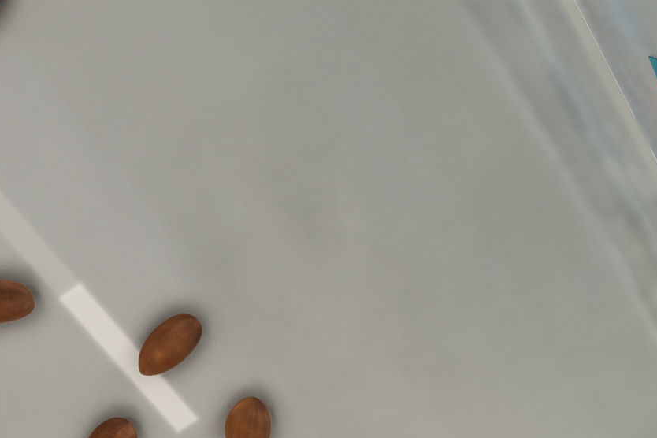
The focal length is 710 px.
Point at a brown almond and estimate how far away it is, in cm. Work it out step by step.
Position in the image: (248, 413)
Edges: (224, 430), (271, 430)
Apparent size = 271 - 224 = 47 px
Physical size ~ 1.2 cm
Depth = focal length * physical size / apparent size = 710 * 1.2 / 47 = 18.1 cm
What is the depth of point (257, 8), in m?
0.148
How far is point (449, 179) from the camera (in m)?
0.161
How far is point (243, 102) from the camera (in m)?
0.155
